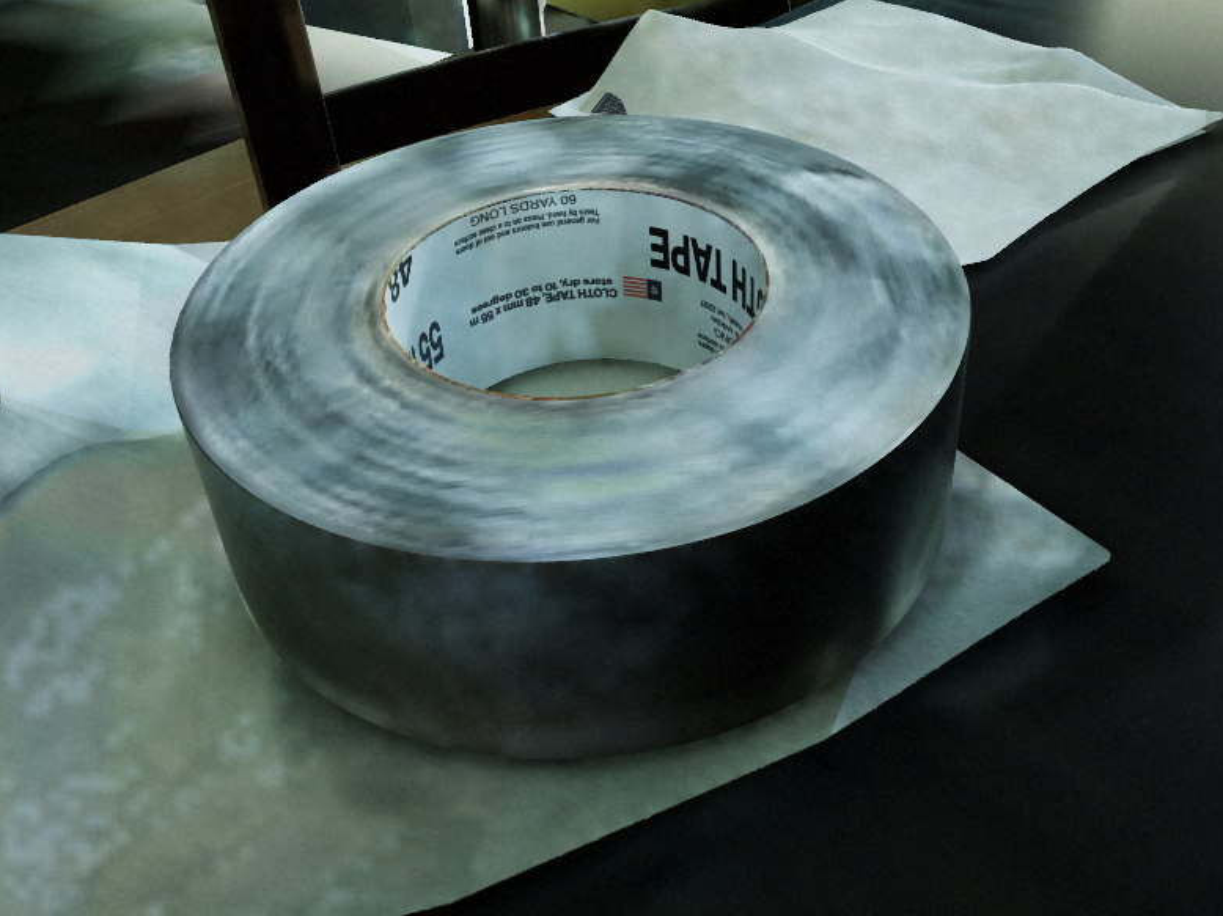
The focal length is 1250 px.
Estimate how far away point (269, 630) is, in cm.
22.7
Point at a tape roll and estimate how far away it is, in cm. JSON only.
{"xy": [538, 523], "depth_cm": 19.1}
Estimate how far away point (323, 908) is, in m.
0.181
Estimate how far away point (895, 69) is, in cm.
43.7
